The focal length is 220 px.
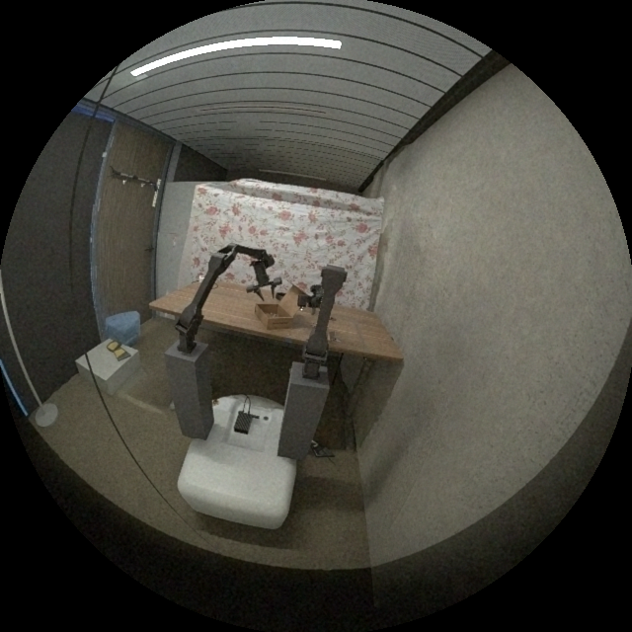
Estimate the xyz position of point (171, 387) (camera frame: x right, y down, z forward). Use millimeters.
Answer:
(-606, 300, 753)

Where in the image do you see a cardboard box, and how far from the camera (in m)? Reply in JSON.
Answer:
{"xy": [286, 321], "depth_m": 1.118}

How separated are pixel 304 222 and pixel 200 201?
0.877 m

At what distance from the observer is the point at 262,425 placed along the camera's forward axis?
1.115m

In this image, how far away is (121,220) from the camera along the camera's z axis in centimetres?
149.0

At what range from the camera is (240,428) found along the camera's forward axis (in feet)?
3.312

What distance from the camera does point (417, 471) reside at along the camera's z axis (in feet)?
2.244

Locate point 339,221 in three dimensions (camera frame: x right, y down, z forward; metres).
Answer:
(0.174, -0.707, 1.544)

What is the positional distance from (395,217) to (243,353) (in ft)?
6.637

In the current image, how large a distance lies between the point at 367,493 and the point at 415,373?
813 mm

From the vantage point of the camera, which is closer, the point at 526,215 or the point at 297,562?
the point at 526,215

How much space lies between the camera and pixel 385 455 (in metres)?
0.990

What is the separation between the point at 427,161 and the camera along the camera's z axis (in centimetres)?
107.2

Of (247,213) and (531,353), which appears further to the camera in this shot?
(247,213)

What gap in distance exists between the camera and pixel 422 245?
1.114m

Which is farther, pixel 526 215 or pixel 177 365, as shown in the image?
pixel 177 365

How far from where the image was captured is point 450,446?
564 mm

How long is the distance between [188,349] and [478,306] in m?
1.061
